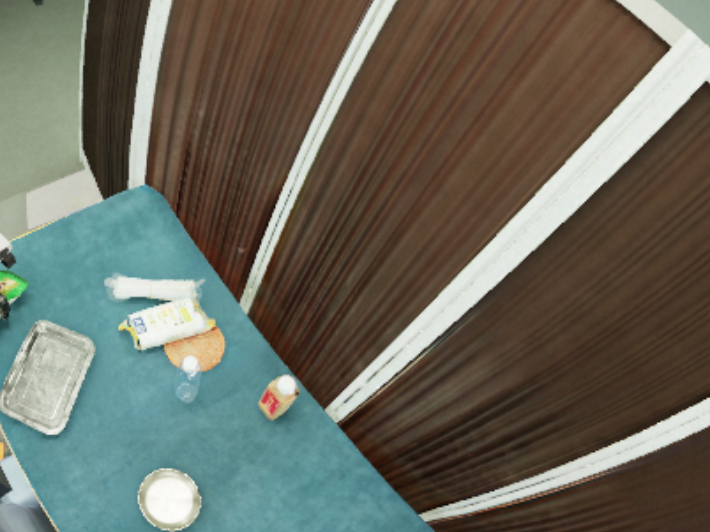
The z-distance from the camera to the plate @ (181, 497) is 818 mm.
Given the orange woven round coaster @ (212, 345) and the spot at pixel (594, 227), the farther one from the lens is the orange woven round coaster @ (212, 345).
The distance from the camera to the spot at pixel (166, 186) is 1251 mm.
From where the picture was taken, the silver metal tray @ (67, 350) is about 897 mm away.
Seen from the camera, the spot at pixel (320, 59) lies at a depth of 846 mm.
